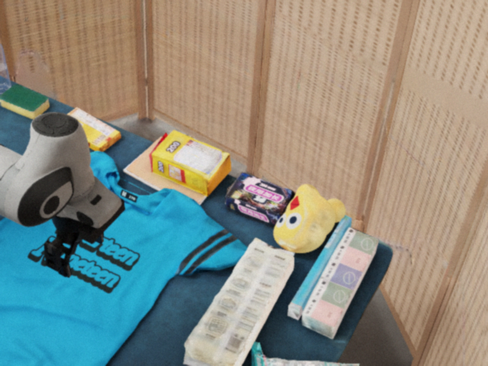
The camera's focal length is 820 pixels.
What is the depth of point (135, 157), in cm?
204.7
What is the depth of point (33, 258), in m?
1.81
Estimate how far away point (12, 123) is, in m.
2.09
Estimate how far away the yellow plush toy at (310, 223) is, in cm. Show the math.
Actual size ≈ 11.0 cm
Edges: (286, 208), (327, 234)
Apparent size = √((327 - 286)² + (234 - 208)²) = 49 px
Distance from the camera = focal length × actual size / apparent size = 820 × 11.0 / 49 = 184.1 cm
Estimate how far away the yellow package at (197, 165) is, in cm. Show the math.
Actual size ≈ 18.2 cm
Edges: (154, 146), (224, 177)
Apparent size = √((224 - 154)² + (177 - 146)²) = 77 px
Distance from the camera = focal length × actual size / apparent size = 820 × 18.2 / 77 = 193.8 cm
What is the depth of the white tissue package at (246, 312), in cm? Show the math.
Actual size ≈ 11.7 cm
Edges: (215, 295), (265, 322)
Apparent size = √((265 - 215)² + (322 - 295)²) = 57 px
Distance from the camera = focal length × actual size / apparent size = 820 × 11.7 / 57 = 168.3 cm
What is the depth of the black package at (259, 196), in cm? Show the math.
Actual size ≈ 9.5 cm
Edges: (252, 216), (265, 180)
Apparent size = √((265 - 252)² + (216 - 180)²) = 38 px
Distance from the camera = focal length × actual size / apparent size = 820 × 9.5 / 38 = 205.0 cm
